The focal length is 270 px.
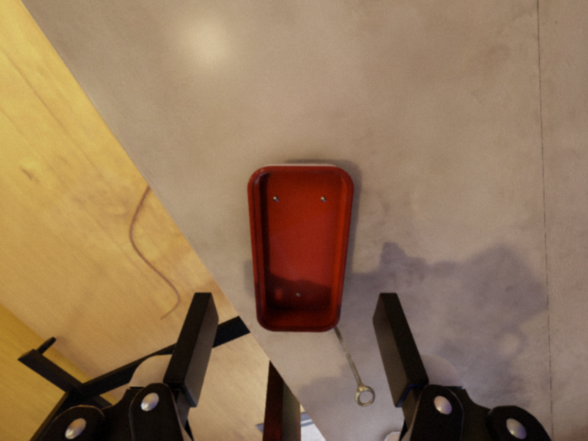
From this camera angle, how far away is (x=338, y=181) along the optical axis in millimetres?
138

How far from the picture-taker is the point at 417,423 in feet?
0.25

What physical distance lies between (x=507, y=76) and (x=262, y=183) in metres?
0.14

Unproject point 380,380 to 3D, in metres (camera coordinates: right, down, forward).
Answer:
(0.079, 0.146, 0.247)

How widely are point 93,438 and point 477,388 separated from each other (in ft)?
0.99

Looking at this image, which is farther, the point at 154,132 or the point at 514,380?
the point at 514,380

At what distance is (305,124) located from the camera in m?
0.15

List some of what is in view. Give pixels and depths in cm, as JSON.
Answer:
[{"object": "red toy wagon", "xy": [295, 253], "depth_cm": 15.7}]

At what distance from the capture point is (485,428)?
8.0 centimetres

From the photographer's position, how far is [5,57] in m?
0.79

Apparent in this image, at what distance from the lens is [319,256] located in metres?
0.16

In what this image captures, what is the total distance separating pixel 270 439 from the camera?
618mm

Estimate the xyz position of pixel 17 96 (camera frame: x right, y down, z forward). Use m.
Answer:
(-0.855, -0.384, 0.838)

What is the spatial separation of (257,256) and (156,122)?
0.09 m

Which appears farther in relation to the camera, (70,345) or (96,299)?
(70,345)

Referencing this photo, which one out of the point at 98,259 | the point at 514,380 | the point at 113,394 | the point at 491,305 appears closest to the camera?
the point at 491,305

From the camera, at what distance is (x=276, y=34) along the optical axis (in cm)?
13.3
